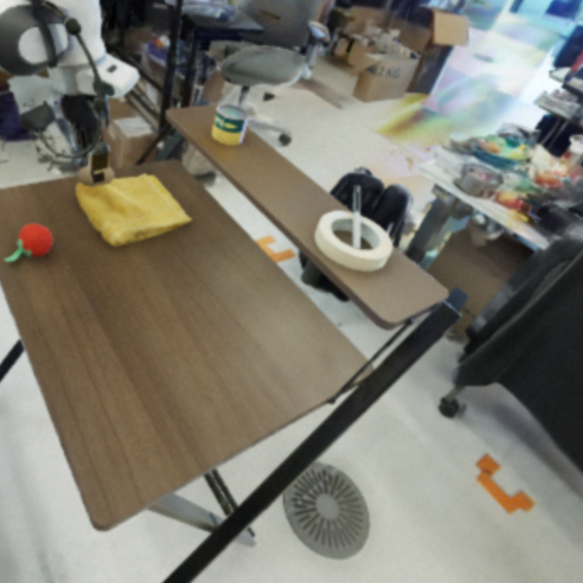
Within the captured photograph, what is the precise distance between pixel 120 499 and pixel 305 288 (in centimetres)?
143.1

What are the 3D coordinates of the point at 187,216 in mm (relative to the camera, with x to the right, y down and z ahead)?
(-209, -153, 890)

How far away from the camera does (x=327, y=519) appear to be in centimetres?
135.5

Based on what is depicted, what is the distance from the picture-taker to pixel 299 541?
129.4cm

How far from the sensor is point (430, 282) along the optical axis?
0.757 m

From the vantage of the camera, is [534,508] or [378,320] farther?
[534,508]

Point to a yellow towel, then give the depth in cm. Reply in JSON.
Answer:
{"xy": [125, 201], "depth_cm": 84.0}

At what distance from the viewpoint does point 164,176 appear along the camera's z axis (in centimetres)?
97.3

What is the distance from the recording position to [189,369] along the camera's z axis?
0.671m

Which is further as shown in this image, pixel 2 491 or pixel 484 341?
pixel 484 341

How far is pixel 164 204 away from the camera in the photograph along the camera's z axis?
877 mm

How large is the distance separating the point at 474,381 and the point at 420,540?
1.479ft

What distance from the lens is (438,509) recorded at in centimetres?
148.5

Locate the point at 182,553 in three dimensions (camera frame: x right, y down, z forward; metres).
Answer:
(-0.271, 0.592, 1.179)

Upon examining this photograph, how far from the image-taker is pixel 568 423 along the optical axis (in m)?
1.417

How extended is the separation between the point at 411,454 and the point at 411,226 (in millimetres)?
1227

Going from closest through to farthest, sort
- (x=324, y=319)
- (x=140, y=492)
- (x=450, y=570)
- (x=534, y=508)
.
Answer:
(x=140, y=492)
(x=324, y=319)
(x=450, y=570)
(x=534, y=508)

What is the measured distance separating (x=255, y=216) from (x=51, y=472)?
133.9cm
